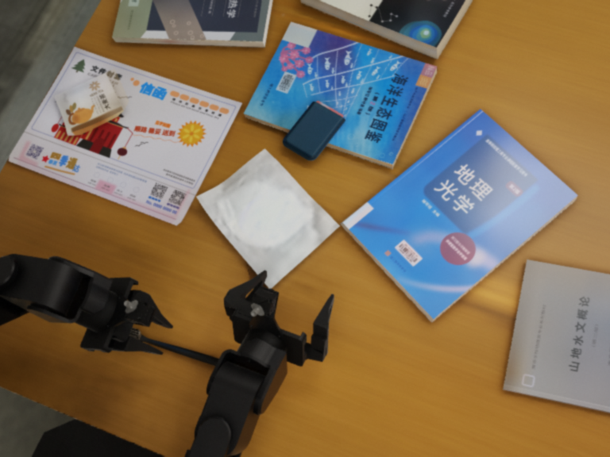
Query: From the surface at (x=316, y=109), how far is the small white tea sachet near (x=105, y=91)?
Result: approximately 1.2 feet
Query: Where along the depth axis is the blue book near (x=360, y=73), counting from the camera?
Result: approximately 4.6 feet
Query: Give me the depth of the blue card holder near (x=308, y=130).
Result: approximately 4.5 feet
Query: Compute the depth of the black toothbrush near (x=181, y=351) in camera coordinates.
Result: approximately 4.2 feet
Query: What distance is the blue textbook near (x=450, y=193) from the camera at?
Result: approximately 4.2 feet
Query: The small white tea sachet near (x=105, y=91) — depth?
Result: approximately 4.8 feet
Query: How much distance separates the camera from the surface at (x=263, y=30)?
Result: approximately 4.7 feet
Query: the depth at the surface at (x=545, y=92)?
Result: approximately 4.4 feet
